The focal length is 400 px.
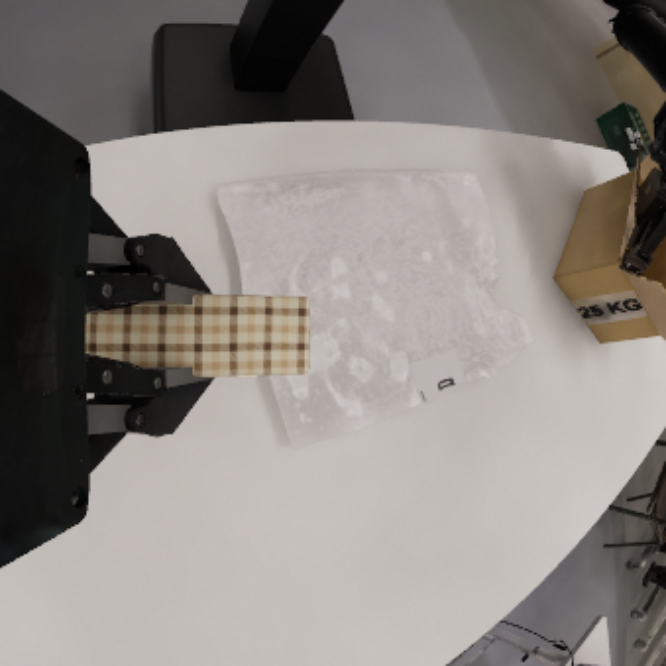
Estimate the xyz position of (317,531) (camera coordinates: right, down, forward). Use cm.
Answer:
(-1.6, 16.1, 30.2)

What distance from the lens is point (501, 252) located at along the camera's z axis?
1.395ft

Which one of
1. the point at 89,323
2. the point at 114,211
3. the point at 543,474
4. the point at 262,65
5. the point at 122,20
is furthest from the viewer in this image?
the point at 122,20

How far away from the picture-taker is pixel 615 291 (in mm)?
404

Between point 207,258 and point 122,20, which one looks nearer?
point 207,258

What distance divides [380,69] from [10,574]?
182.4 centimetres

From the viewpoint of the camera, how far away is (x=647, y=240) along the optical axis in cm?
32.9

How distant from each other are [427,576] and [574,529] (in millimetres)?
270

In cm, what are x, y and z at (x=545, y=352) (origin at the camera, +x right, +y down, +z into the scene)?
(25.6, 2.6, 44.2)

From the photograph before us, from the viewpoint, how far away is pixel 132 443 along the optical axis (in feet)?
0.830

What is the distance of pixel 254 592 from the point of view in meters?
0.273

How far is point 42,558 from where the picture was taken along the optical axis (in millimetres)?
209

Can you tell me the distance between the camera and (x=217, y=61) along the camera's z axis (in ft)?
2.897

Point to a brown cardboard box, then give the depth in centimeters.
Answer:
(598, 264), 39.9 centimeters

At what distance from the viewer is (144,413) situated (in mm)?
114

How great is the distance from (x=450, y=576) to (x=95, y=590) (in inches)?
12.94

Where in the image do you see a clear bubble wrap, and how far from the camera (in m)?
[391,272], 0.334 m

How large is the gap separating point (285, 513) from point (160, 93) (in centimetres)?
98.6
